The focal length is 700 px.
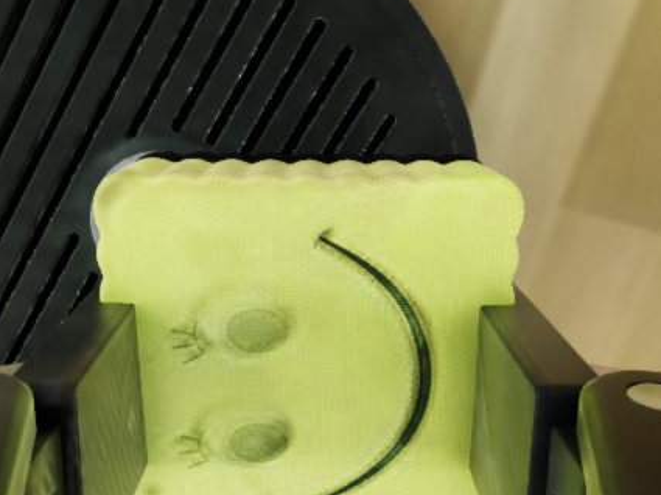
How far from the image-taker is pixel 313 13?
4.76 inches

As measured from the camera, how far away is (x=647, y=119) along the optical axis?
158 millimetres

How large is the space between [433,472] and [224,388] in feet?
0.10

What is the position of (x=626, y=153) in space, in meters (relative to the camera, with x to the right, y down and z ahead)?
(0.066, -0.021, 0.160)

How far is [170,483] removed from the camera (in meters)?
0.09

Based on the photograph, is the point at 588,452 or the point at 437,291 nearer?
the point at 588,452

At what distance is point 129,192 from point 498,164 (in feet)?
0.33

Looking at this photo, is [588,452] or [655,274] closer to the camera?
[588,452]

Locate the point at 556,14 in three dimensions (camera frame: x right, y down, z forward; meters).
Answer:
(0.048, -0.049, 0.152)

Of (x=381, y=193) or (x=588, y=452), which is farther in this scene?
(x=381, y=193)

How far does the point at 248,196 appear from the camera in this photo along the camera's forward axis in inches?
3.15

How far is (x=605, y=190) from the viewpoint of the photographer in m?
0.16

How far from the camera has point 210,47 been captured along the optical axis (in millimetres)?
122

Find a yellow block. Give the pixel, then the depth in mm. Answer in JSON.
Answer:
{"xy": [227, 280], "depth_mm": 82}

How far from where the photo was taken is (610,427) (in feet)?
0.16

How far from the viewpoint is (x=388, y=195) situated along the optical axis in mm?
81

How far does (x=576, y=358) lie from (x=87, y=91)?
9.5 centimetres
